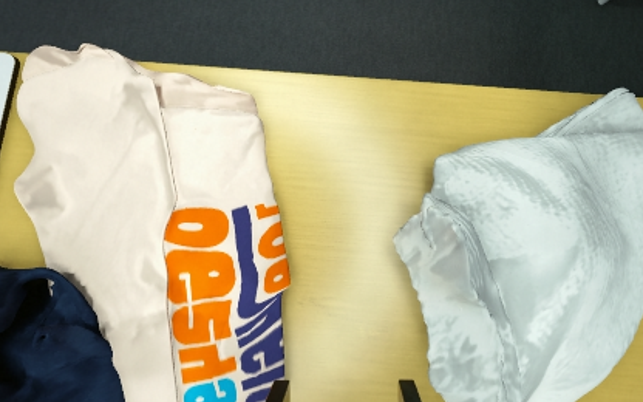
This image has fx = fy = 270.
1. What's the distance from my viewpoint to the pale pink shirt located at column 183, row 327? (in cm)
About 24.0 cm.
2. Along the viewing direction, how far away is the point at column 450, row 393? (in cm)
About 18.2 cm.
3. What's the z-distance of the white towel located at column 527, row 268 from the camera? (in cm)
About 17.7 cm.
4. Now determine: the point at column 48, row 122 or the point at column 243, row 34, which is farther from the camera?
The point at column 243, row 34.
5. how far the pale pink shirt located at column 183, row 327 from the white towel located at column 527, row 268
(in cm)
About 27.2 cm.
